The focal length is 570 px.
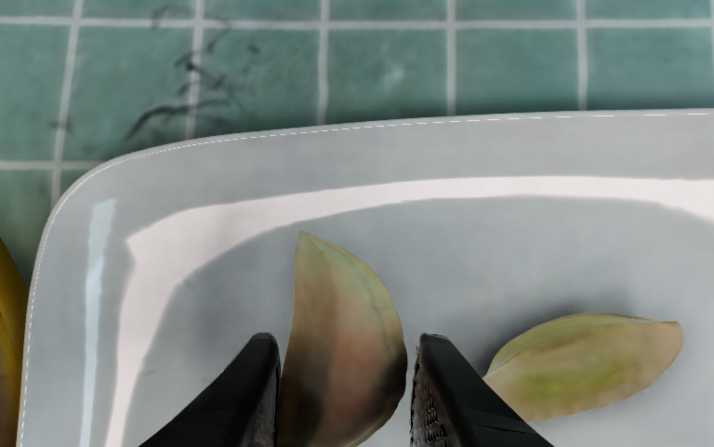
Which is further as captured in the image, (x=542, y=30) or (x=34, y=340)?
(x=542, y=30)

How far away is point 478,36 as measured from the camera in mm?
175

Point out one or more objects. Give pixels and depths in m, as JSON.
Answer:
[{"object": "peach dumpling", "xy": [344, 369], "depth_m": 0.105}]

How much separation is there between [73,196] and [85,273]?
0.021 meters

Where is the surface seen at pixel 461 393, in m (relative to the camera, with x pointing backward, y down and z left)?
(-0.087, 0.026, -0.016)

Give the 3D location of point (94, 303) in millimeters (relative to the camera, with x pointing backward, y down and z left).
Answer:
(-152, 21, 70)

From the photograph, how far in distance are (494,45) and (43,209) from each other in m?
0.145

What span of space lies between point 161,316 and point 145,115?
6.1 centimetres

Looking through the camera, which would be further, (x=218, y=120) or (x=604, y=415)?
(x=218, y=120)

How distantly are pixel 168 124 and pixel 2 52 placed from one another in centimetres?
6.0

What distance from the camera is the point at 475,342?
0.507 ft

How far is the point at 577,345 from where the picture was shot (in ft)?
0.447

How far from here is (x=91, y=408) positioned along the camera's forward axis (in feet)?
0.500

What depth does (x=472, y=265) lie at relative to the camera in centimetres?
15.8

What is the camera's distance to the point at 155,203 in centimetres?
15.3

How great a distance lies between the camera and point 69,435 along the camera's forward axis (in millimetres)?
149

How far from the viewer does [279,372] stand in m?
0.113
